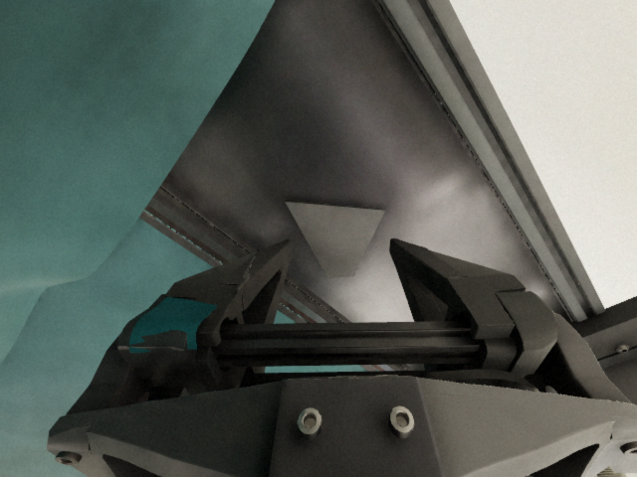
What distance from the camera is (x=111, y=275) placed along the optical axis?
0.736 ft

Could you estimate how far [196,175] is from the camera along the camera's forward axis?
0.172 m

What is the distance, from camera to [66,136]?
11.7 cm

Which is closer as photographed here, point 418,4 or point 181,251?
point 418,4

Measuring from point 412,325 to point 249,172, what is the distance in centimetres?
13.0

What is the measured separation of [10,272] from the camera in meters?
0.181

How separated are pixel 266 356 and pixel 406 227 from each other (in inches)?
5.06

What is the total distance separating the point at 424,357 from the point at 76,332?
326 millimetres

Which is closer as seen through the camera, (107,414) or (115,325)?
(107,414)

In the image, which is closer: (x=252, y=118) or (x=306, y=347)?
(x=306, y=347)

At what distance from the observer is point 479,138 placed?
0.126 m

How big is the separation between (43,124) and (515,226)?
24.3 centimetres

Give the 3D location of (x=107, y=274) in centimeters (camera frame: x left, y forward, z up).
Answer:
(16.6, 22.4, -2.9)

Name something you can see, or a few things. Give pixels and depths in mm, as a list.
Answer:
- plate (334, 247): 189 mm

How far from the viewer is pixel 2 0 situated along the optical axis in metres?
0.069

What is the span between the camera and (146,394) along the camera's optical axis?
0.300 ft

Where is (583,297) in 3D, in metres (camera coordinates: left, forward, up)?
(-0.202, 0.183, -0.045)

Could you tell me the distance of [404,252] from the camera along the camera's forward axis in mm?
138
